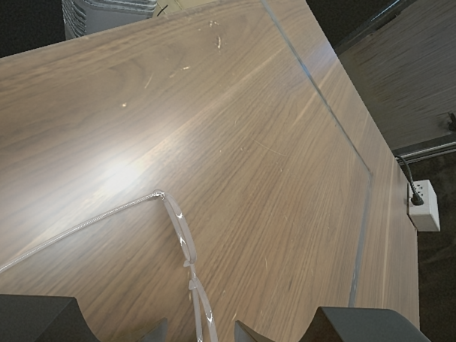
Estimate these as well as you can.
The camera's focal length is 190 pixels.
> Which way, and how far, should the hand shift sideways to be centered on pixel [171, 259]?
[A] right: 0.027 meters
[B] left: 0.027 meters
B
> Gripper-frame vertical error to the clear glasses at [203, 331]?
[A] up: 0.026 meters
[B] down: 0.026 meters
B
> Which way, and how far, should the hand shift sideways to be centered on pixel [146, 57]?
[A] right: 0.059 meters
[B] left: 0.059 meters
B
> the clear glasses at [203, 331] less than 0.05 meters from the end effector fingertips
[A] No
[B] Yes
B
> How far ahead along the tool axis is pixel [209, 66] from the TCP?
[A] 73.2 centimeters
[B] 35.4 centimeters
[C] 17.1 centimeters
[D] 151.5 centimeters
C
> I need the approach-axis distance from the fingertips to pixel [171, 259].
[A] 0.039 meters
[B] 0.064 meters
A
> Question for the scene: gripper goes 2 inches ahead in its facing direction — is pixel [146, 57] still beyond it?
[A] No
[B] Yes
B
